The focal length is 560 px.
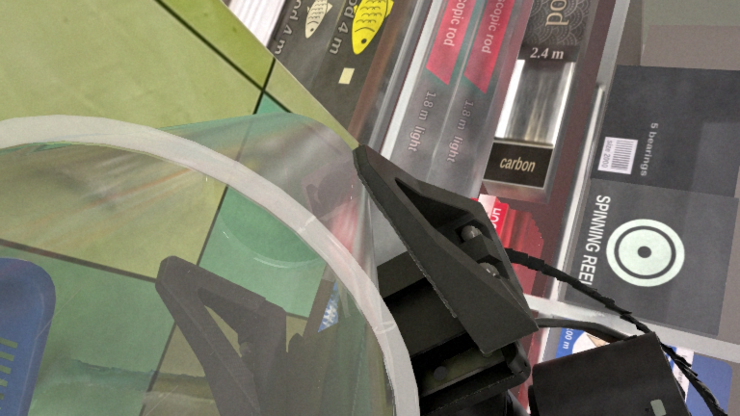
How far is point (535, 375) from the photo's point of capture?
0.27 meters

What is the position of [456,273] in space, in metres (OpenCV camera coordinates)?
(0.028, 0.021, 0.179)

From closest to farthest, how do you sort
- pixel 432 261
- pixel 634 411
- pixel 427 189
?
pixel 432 261 < pixel 427 189 < pixel 634 411

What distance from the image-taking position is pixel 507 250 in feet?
1.04

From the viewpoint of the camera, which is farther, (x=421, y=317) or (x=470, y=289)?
(x=421, y=317)

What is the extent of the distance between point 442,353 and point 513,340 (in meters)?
0.05

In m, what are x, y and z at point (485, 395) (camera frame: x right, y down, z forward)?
(0.043, 0.069, 0.207)

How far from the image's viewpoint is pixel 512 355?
0.20m

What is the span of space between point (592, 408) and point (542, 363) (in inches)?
1.42

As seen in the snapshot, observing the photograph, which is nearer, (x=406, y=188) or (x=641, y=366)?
(x=406, y=188)

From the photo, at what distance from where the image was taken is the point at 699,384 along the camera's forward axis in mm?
242

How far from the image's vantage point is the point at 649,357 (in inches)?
9.46

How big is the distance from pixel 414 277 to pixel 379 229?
0.05 metres

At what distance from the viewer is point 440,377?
211mm

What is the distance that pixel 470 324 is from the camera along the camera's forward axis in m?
0.18

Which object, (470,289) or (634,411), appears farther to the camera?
(634,411)

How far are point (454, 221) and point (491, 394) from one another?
67mm

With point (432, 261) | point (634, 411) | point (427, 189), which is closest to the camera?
point (432, 261)

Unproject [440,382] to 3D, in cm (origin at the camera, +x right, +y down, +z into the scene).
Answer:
(2.7, 6.6, 20.9)

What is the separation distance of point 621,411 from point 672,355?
0.04m

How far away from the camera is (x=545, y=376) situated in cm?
26.1

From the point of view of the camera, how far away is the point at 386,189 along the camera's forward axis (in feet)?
0.56
